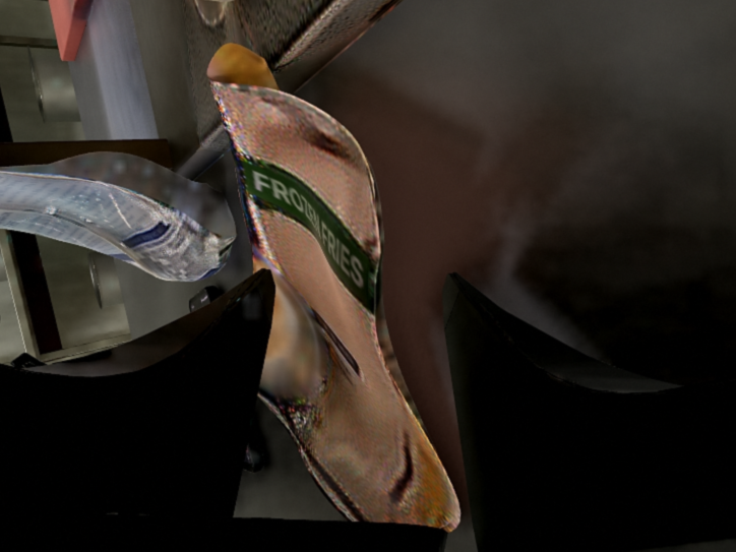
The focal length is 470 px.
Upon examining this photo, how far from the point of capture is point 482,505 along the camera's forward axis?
0.109 metres

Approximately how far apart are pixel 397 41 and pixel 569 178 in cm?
8.8

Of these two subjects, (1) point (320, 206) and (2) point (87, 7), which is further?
(2) point (87, 7)

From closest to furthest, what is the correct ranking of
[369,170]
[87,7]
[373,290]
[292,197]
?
[369,170]
[373,290]
[292,197]
[87,7]

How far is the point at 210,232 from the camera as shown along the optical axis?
0.350 m

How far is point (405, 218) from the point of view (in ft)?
0.636

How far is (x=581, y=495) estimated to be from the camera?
62mm

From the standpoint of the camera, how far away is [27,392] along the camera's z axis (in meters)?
0.046

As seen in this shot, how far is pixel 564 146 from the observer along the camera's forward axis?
0.133 metres

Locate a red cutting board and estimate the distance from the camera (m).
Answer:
(66, 18), 0.688 m

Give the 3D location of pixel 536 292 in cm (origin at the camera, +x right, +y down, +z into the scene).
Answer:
(5.3, 0.5, 14.9)

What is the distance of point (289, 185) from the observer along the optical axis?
206mm

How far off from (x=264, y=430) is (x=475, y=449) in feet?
1.010

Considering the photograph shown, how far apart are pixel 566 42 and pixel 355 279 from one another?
0.310 feet

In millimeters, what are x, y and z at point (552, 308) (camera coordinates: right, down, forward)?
(57, 10, 146)

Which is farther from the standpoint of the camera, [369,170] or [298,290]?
[298,290]

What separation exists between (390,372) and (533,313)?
57 millimetres

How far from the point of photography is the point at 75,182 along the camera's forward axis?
10.71 inches
